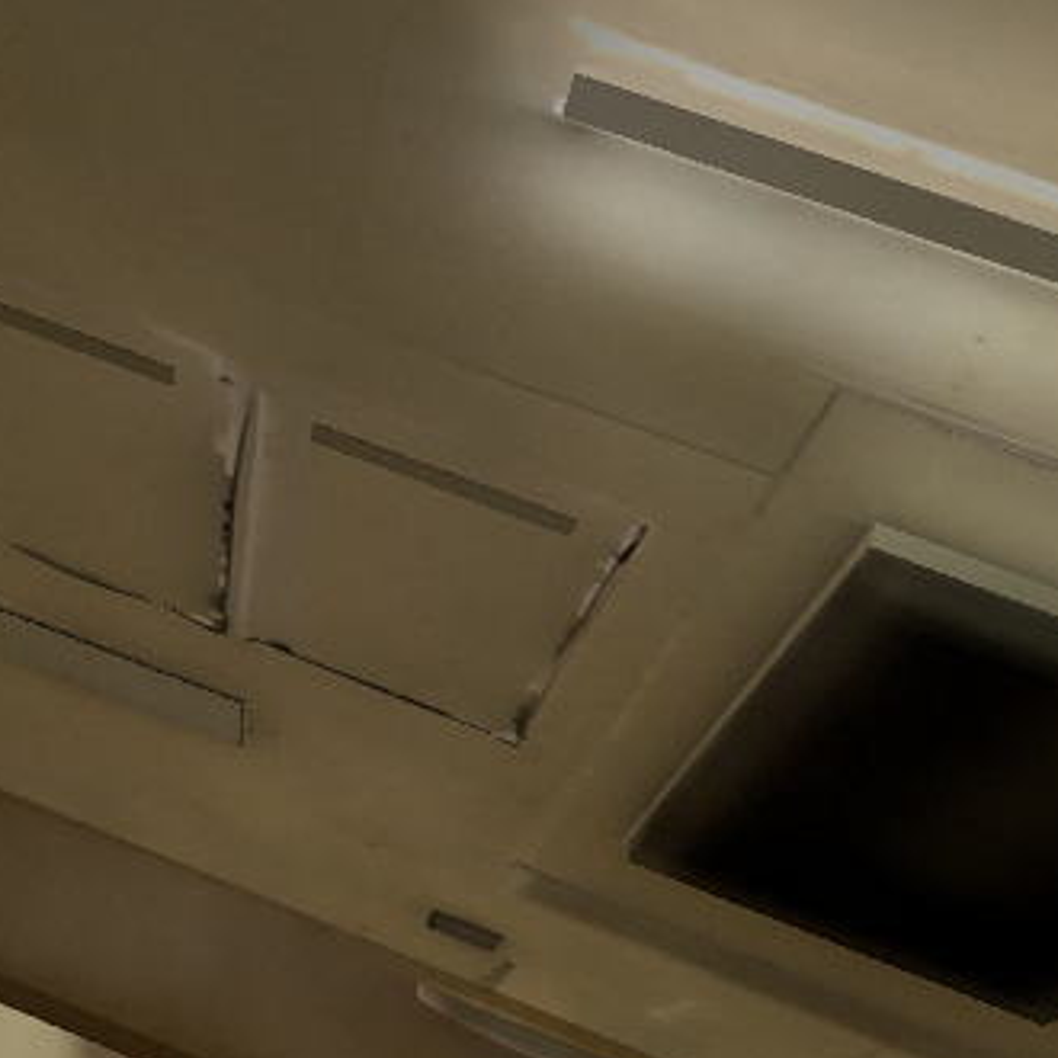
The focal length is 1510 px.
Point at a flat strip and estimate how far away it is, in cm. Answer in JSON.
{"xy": [319, 434], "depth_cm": 79.0}
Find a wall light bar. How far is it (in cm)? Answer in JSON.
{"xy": [700, 129], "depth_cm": 53.9}
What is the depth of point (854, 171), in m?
0.530
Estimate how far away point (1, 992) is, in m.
2.239
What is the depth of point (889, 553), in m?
0.679
